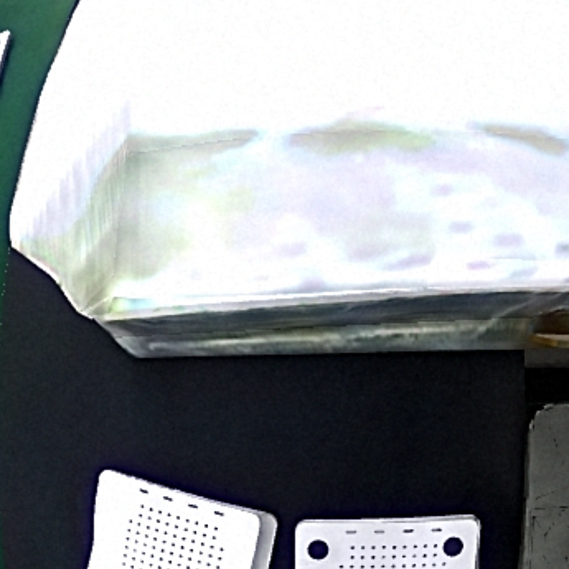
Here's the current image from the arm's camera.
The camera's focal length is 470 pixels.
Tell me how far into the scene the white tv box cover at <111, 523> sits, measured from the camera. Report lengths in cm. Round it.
about 24 centimetres
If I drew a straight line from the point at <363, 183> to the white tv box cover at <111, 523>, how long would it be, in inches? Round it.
about 9 inches
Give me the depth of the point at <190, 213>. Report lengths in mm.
about 220 millimetres
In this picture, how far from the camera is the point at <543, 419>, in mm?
about 673 millimetres
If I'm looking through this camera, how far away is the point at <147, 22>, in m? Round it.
about 0.19 metres
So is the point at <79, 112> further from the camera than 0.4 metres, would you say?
no
